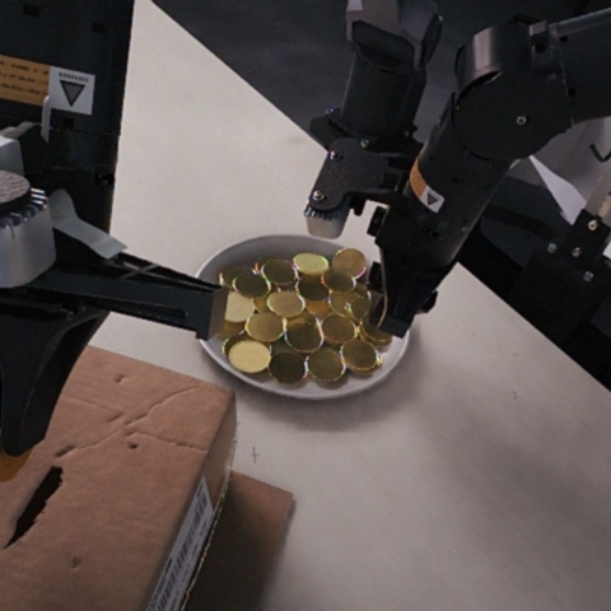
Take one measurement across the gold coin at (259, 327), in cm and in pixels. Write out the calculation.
Actual size ≈ 3.4 cm
Edge pixels: (245, 327), (285, 327)
Apparent size = 285 - 245 = 40 px
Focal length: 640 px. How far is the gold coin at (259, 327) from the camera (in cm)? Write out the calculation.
Depth = focal length · actual size / apparent size = 640 · 3.4 / 40 = 54.4 cm
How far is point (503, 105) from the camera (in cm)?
35.3
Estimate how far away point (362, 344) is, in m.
0.572
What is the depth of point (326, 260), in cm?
64.7
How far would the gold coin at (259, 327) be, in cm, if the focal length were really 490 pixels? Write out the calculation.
Depth = focal length · actual size / apparent size = 490 · 3.4 / 40 = 41.6 cm
